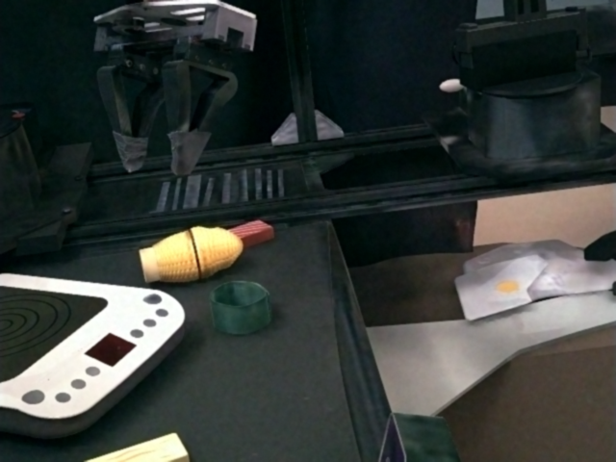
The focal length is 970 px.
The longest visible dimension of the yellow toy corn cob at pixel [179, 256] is 80 mm.
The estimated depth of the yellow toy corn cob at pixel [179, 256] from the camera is 739 mm.
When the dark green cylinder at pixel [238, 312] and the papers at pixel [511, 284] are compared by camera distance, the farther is the papers.
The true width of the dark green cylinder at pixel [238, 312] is 41 mm.
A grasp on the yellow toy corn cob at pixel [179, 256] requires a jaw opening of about 38 mm.
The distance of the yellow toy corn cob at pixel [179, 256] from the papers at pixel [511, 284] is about 402 mm.
